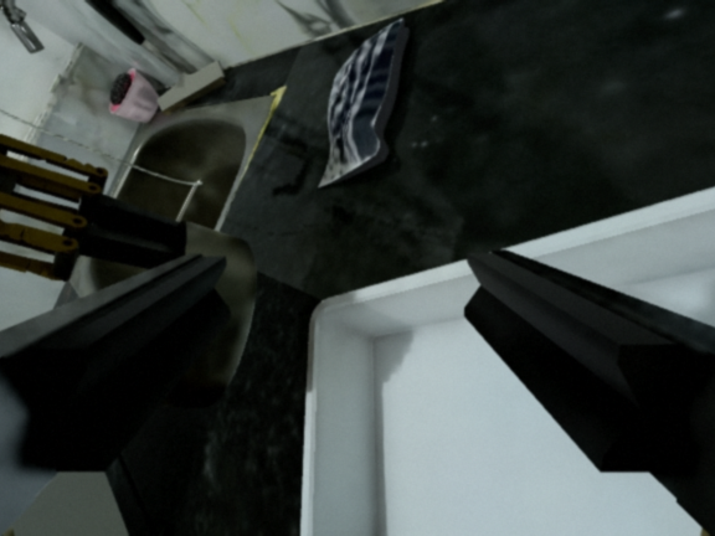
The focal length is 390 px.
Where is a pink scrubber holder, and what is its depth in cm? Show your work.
Pixel: (145, 107)
Edge pixels: (127, 119), (147, 81)
Apparent span = √((147 - 127)² + (119 - 81)²) = 43 px
Real span ≈ 10.0 cm
Depth = focal length × real span / apparent span = 390 × 10.0 / 43 = 90.7 cm
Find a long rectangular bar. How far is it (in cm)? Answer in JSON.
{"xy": [204, 77], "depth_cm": 71.7}
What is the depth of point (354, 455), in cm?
25.8
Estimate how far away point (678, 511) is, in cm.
16.8
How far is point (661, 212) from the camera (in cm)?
16.2
